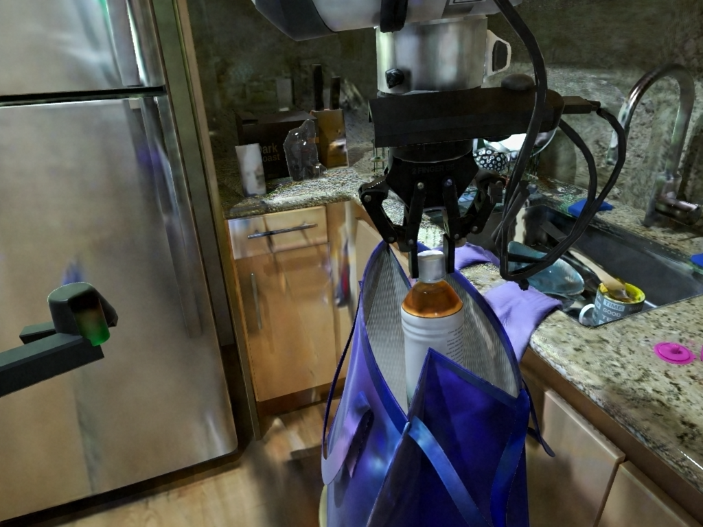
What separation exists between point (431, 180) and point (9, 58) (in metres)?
0.93

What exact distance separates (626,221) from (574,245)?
13.9 cm

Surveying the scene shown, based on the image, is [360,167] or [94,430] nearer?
[94,430]

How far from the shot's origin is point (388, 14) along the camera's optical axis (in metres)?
0.25

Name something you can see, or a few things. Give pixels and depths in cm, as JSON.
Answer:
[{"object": "door", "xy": [301, 291], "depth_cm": 149.2}]

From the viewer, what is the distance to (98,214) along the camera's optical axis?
105.7 centimetres

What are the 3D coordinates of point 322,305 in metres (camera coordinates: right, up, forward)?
(-0.099, -0.143, 1.544)

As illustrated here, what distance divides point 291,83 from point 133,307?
1.02m

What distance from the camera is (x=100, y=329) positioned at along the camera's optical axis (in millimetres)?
319

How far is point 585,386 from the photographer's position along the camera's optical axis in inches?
24.28

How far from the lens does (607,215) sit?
1.12 metres

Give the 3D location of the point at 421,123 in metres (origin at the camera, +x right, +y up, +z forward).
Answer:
(0.046, 0.092, 0.298)

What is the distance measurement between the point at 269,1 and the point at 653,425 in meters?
0.60

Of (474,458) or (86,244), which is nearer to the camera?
(474,458)

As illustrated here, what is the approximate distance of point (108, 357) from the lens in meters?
1.21

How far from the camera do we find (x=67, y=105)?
37.32 inches

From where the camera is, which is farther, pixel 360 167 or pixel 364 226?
pixel 360 167

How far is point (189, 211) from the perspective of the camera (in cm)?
114.8
